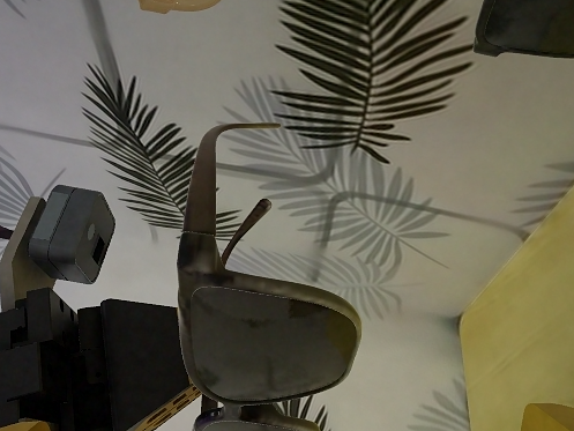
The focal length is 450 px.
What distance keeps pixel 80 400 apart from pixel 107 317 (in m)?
0.038

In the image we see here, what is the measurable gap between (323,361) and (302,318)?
2.2cm

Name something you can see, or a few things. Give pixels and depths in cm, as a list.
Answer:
- dark brown sunglasses [288,350]: 12.1 cm

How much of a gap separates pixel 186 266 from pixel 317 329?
1.52 inches

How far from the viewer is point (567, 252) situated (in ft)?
1.137

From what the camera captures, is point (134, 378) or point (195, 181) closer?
point (195, 181)

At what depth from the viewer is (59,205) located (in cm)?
22.4

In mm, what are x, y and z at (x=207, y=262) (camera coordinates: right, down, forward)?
(-18, 11, 102)

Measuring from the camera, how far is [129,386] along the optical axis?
19.1 cm

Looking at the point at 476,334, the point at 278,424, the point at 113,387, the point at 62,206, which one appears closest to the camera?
the point at 278,424

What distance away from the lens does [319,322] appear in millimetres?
114

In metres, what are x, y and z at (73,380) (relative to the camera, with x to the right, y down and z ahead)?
(-0.094, 0.073, 0.197)

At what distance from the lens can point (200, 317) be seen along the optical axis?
0.372ft

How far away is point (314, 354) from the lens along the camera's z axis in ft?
0.406

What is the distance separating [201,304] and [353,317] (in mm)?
39

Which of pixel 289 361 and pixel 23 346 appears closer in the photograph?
pixel 289 361

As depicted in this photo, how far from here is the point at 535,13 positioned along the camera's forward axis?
14.4cm

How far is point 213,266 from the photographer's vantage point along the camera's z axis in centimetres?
10.2
